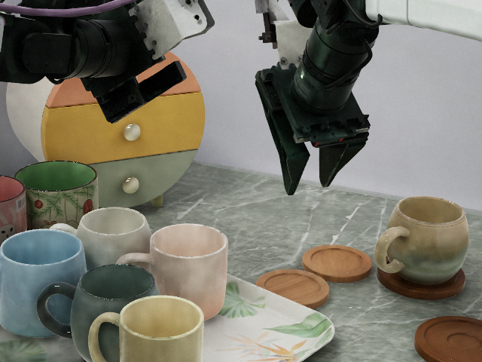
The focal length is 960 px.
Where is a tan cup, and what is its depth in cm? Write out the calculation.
Position in the image: (420, 254)
Edges: (409, 281), (441, 198)
Apparent span = sqrt((441 - 409)^2 + (281 - 198)^2) = 89 px
True span: about 11.7 cm
Distance from the camera = focal length * true span / apparent span = 960 * 11.7 / 89 = 126.2 cm
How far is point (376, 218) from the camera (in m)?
1.40
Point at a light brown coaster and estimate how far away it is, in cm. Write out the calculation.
Position in the image: (324, 265)
Edges: (302, 260), (371, 266)
Apparent span = sqrt((371 - 302)^2 + (266 - 260)^2) = 69 px
True span: about 9.0 cm
Distance from the camera = focal length * true span / apparent span = 960 * 9.0 / 69 = 125.2 cm
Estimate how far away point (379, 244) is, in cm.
114.9
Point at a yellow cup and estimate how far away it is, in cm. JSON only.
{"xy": [140, 332], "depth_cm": 96.1}
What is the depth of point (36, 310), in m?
1.01
